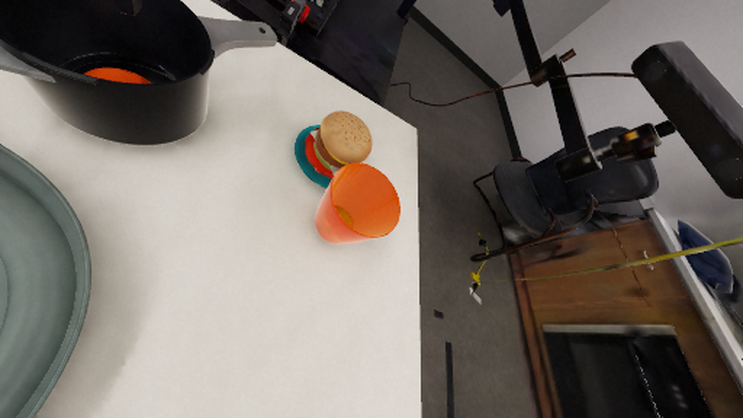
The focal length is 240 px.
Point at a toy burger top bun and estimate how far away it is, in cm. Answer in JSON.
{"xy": [351, 134], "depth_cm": 26.5}
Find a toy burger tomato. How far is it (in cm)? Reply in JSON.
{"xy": [311, 148], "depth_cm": 28.6}
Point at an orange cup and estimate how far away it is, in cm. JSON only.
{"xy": [366, 211], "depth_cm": 28.4}
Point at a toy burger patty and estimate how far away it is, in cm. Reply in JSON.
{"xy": [318, 144], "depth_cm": 27.1}
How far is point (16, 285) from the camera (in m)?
0.143
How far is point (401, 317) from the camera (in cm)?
29.3
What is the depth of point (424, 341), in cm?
119.8
